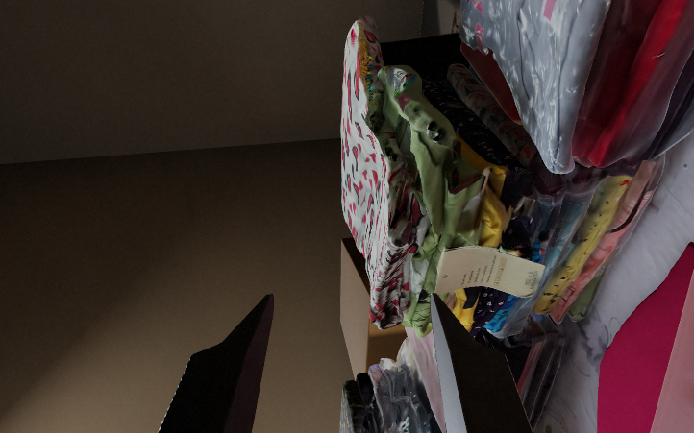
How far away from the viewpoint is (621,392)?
0.587 m

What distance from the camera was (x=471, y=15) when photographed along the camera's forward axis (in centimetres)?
51.1

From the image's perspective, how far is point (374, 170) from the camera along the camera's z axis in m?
0.644

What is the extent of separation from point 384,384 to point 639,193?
2.183 feet

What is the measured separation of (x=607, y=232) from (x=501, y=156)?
0.167 metres

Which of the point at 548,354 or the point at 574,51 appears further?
the point at 548,354

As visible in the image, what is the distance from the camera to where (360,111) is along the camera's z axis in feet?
1.938

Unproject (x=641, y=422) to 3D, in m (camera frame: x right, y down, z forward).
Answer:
(0.311, 0.213, 0.564)

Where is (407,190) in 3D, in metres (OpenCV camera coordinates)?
(0.059, -0.026, 0.495)

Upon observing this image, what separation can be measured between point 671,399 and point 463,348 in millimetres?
190

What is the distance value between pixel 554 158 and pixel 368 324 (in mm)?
888

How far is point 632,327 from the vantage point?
1.820 feet

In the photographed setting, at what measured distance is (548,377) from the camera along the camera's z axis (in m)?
0.744

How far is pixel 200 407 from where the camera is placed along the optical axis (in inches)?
4.27

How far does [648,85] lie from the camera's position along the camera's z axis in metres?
0.342

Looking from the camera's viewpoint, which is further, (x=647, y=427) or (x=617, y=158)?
(x=647, y=427)

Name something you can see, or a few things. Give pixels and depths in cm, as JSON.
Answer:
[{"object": "folded clothes", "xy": [428, 160], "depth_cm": 46.4}, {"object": "folded heart print garment", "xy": [361, 98], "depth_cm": 59.9}]

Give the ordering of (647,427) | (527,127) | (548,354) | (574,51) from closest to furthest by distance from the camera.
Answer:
(574,51) → (527,127) → (647,427) → (548,354)
